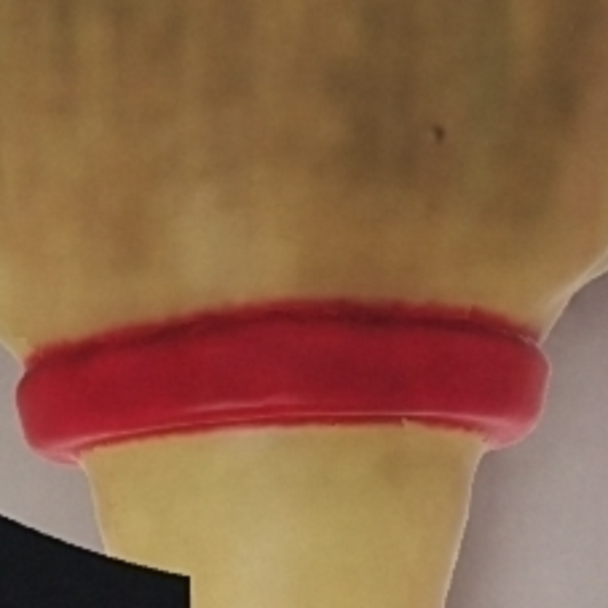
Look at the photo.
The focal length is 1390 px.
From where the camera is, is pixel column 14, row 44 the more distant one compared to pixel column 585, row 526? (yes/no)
No.

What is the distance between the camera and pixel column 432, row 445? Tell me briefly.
Around 123 millimetres.

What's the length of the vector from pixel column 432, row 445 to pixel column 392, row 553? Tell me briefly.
10 millimetres

